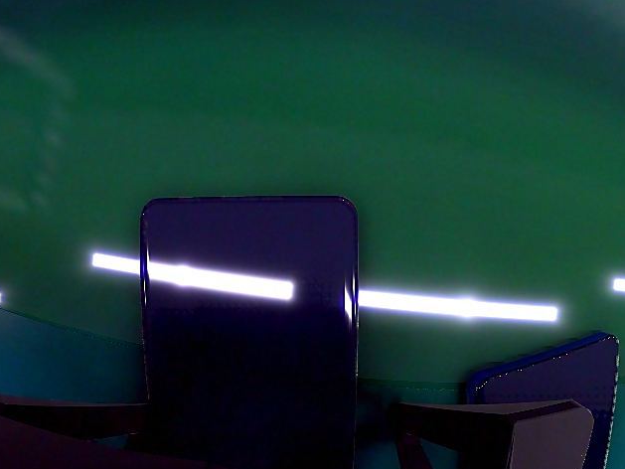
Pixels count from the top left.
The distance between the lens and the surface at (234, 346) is 0.114 meters.
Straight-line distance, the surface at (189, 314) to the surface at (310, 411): 0.051 meters.
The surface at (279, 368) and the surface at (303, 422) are 0.021 meters apart.
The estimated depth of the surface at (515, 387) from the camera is 0.114 meters.
